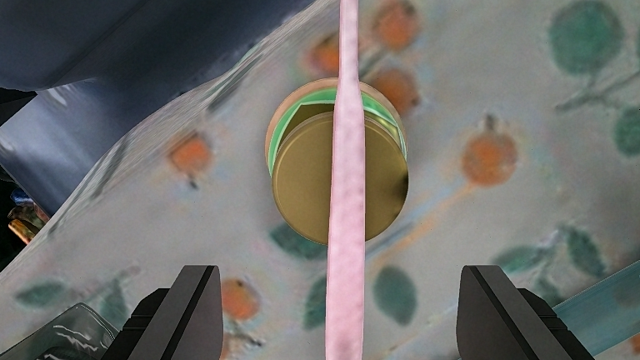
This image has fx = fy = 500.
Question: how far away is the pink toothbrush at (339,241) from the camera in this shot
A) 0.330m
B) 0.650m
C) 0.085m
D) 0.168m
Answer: D

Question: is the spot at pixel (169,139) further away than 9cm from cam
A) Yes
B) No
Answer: A

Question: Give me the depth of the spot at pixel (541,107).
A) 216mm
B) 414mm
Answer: A

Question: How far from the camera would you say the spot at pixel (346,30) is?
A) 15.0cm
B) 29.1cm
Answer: A

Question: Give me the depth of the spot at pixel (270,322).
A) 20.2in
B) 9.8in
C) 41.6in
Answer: B

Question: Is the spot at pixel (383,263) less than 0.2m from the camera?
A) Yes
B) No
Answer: B

